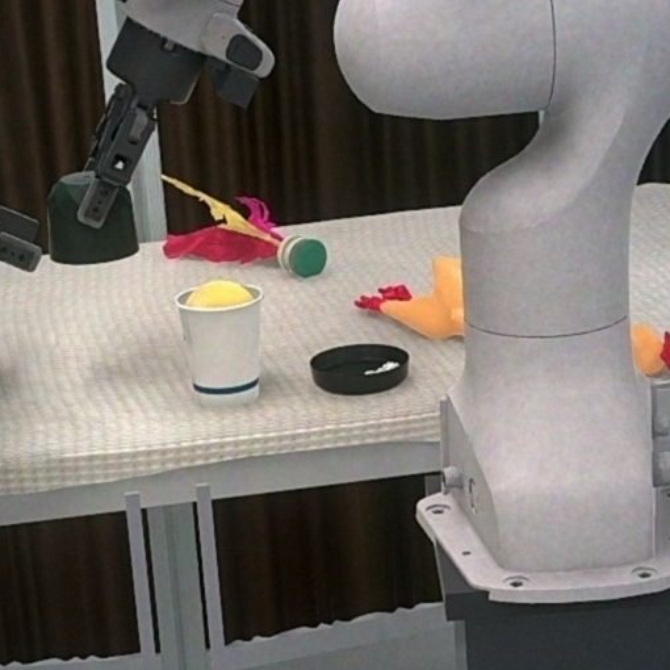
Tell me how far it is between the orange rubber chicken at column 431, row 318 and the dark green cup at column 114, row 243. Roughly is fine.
28 centimetres

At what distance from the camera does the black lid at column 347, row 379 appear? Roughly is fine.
178 centimetres

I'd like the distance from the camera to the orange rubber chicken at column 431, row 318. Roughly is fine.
191 centimetres

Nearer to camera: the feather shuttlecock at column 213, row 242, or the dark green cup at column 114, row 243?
The dark green cup

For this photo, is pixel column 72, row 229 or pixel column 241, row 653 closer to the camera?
Pixel column 72, row 229

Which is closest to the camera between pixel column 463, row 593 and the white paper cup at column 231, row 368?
Pixel column 463, row 593

